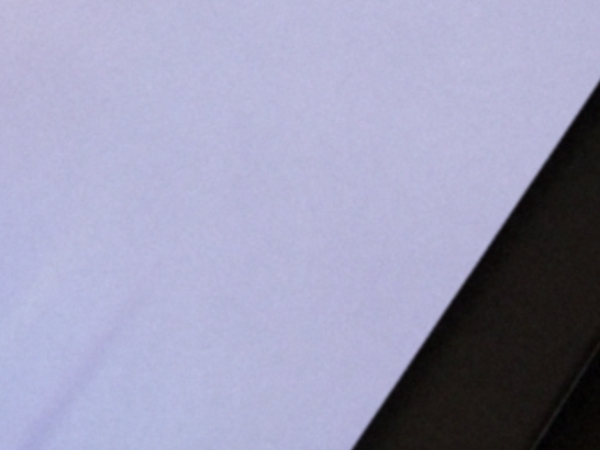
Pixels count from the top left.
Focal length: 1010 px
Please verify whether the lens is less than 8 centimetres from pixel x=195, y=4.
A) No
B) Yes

A

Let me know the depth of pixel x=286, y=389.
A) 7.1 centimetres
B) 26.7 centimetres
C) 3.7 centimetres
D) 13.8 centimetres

D

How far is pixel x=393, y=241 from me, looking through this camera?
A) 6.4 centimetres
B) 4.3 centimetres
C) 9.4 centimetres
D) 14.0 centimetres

D

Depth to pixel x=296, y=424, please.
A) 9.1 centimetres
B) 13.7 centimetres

B

